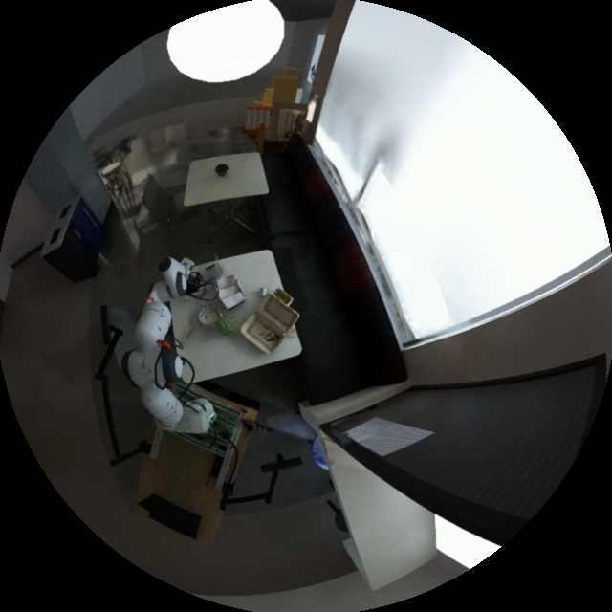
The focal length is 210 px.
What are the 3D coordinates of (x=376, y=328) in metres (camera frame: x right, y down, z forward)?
(0.472, 0.151, 1.380)

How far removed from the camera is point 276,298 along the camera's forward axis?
1.21 metres

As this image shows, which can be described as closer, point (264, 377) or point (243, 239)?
point (264, 377)

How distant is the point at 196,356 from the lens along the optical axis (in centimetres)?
113.8

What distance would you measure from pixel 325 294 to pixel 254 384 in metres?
1.03

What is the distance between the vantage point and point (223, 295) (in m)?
1.21

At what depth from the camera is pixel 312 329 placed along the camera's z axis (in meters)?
1.60

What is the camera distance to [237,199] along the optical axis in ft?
8.20

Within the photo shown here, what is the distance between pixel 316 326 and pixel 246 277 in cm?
63.0

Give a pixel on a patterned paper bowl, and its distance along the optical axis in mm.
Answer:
(207, 323), 1213 mm

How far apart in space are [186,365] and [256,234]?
172.8cm

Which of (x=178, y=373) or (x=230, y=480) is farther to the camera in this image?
(x=230, y=480)

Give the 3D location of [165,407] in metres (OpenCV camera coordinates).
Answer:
(-0.441, 0.320, 0.519)

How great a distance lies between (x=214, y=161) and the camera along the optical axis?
1.73 meters

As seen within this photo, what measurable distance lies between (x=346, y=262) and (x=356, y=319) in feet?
1.44

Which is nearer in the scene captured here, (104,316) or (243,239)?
(104,316)

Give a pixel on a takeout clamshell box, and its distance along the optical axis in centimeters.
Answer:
(280, 317), 126.2 centimeters

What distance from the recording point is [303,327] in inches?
62.58

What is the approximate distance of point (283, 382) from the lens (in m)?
1.87
